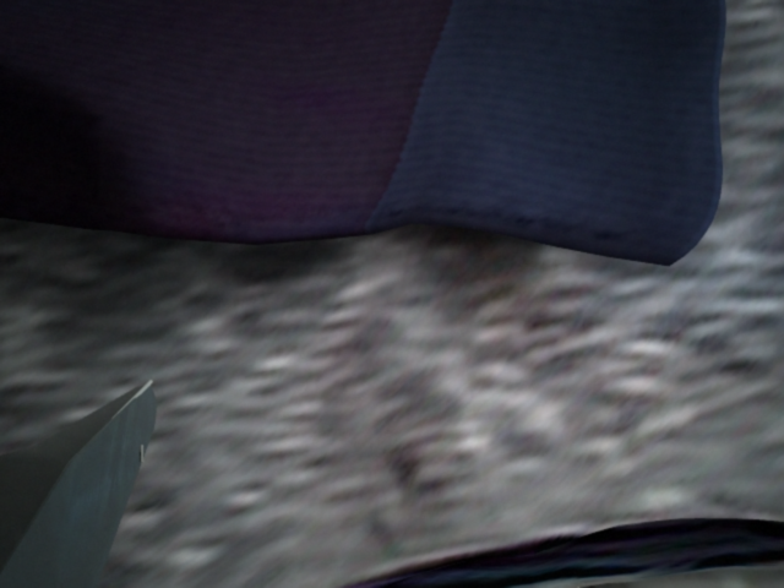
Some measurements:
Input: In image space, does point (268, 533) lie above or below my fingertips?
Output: below
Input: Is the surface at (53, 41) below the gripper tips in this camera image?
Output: no
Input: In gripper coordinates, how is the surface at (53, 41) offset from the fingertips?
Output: 4.6 inches to the left / 1.3 inches up / 5.3 inches forward
